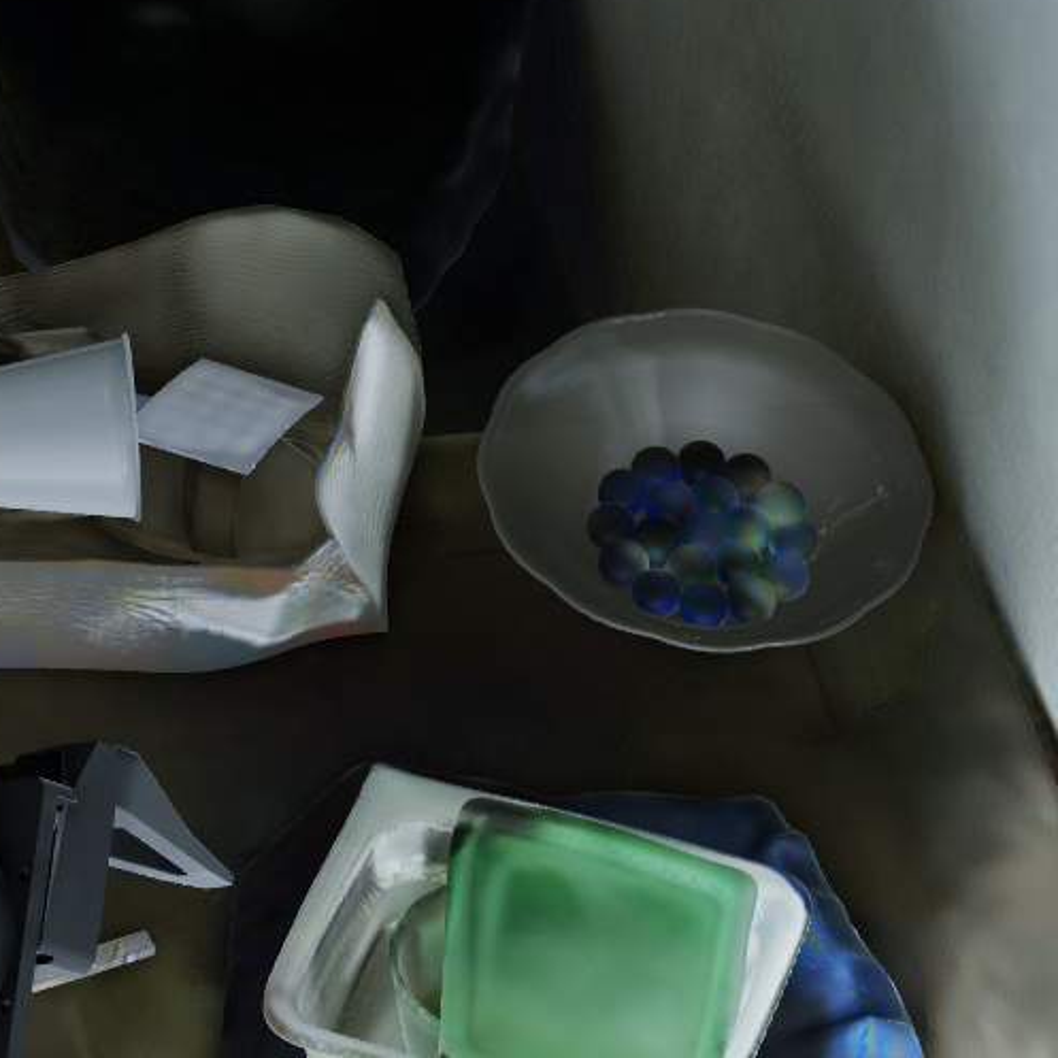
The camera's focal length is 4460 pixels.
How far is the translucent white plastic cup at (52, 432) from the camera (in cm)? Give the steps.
Real span ≈ 7.1 cm
Edges: (48, 356), (58, 510)
Apparent span = √((58 - 48)² + (510 - 356)²) = 154 px
Depth = focal length × real span / apparent span = 4460 × 7.1 / 154 = 205.6 cm
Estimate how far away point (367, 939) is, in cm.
192.6
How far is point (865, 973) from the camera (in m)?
1.904
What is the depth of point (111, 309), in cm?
214.8
